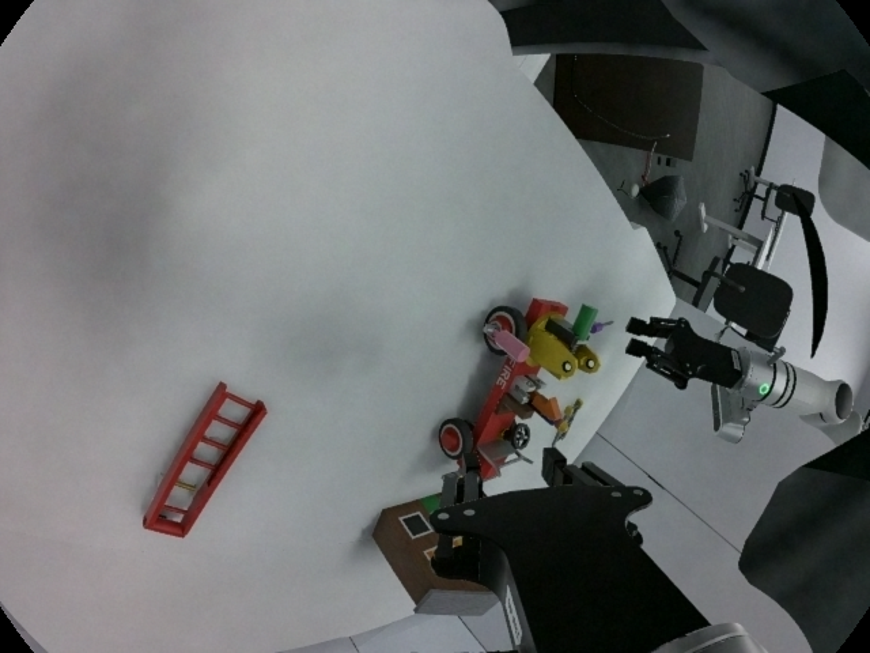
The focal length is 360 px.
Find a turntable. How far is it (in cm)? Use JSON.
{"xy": [549, 344], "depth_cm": 31.0}
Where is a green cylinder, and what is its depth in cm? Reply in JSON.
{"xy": [585, 327], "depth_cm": 30.3}
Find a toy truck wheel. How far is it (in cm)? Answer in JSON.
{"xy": [460, 431], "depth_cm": 37.3}
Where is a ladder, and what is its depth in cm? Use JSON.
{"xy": [148, 518], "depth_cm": 20.2}
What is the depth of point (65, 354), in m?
0.143
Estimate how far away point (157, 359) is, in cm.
18.8
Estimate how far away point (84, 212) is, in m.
0.123
